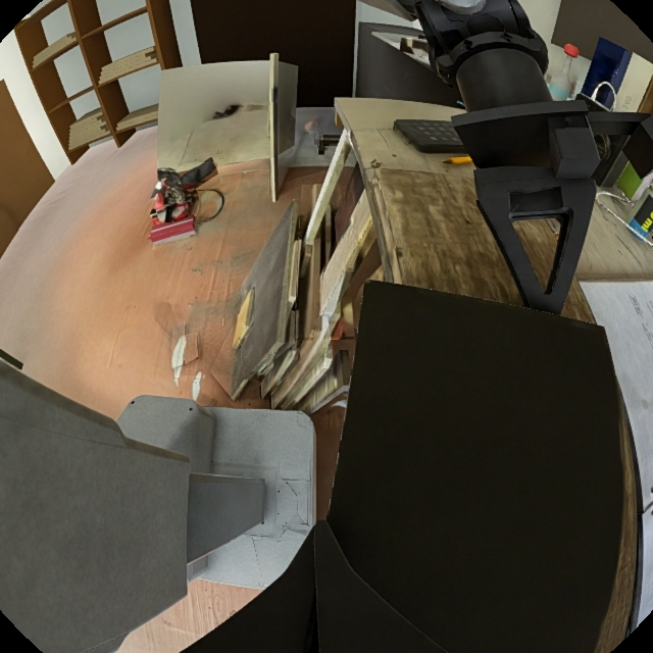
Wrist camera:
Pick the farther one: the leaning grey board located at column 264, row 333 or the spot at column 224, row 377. the spot at column 224, row 377
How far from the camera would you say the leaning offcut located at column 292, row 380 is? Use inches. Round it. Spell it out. twenty-nine inches
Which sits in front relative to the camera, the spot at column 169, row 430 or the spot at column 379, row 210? the spot at column 379, row 210
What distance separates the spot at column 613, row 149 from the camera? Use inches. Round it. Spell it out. ten inches
